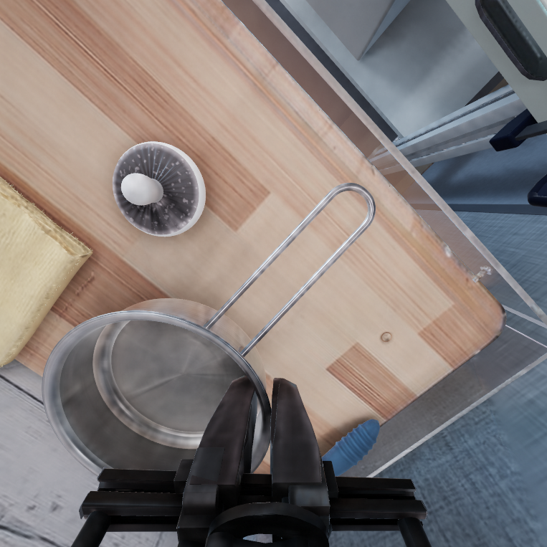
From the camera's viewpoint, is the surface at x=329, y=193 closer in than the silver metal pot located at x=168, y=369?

Yes.

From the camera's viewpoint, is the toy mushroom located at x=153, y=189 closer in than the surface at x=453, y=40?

Yes.

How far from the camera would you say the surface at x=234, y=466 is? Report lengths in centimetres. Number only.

7.5

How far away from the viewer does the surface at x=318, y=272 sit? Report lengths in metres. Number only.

0.088

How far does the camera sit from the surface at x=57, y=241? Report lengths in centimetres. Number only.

14.4

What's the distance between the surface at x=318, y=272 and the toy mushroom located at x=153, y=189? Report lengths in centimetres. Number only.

7.9

